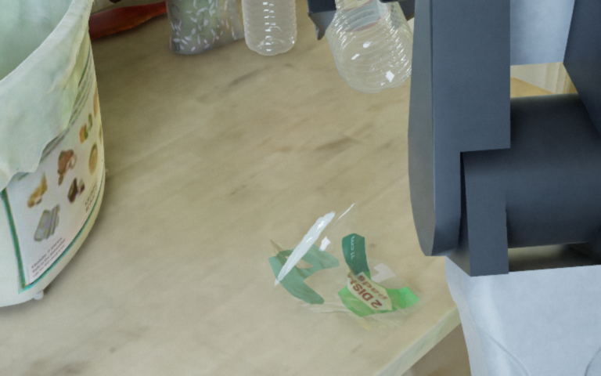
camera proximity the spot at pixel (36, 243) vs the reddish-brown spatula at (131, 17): The spot at pixel (36, 243)
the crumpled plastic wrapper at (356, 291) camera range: 68.4cm
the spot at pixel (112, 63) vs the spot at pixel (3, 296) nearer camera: The spot at pixel (3, 296)
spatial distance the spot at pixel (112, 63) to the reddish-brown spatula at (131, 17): 9.5cm
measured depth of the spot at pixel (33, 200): 67.1cm
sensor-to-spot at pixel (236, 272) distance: 74.0cm
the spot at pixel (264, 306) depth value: 70.8cm
